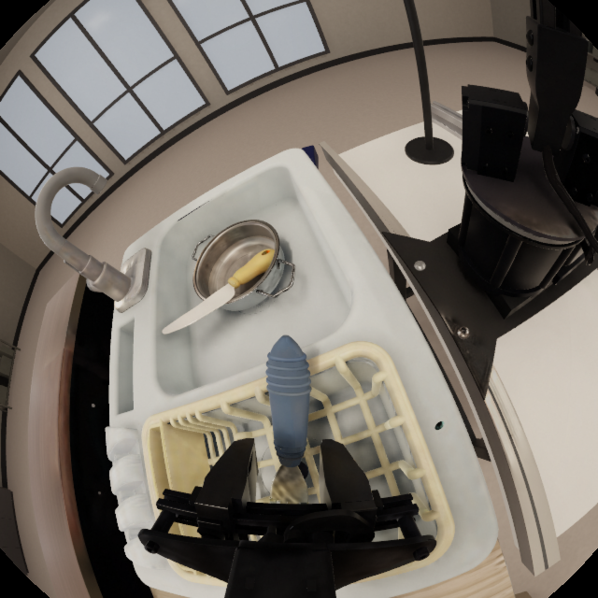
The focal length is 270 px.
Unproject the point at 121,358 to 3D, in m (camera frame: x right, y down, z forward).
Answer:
(-0.179, 0.060, 0.224)

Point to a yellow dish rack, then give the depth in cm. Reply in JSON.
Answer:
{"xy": [384, 363], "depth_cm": 13.1}

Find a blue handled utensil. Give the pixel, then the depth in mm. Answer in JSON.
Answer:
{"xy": [291, 386], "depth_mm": 127}

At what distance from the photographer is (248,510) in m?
0.079

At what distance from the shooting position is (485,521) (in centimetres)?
7.7

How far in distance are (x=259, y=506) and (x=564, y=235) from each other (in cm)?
18.7

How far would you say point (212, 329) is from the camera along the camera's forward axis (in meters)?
0.264

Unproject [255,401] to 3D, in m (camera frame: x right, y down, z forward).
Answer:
(-0.028, 0.066, 0.164)

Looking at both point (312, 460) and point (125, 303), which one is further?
point (125, 303)

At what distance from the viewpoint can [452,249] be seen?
208 millimetres

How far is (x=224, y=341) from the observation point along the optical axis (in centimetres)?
25.2

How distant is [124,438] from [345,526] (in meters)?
0.182

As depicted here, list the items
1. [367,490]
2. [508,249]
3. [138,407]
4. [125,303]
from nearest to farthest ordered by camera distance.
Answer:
[367,490] → [508,249] → [138,407] → [125,303]

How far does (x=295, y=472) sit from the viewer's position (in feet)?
0.464

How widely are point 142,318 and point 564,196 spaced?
0.330 meters

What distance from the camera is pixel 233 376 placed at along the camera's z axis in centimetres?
16.7

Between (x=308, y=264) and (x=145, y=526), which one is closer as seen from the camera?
(x=145, y=526)

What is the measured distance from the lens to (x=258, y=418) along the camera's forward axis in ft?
0.588

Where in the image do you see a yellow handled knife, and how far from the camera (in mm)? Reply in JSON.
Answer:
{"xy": [260, 267], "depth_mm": 250}

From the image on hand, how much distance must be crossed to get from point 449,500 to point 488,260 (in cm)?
15.0
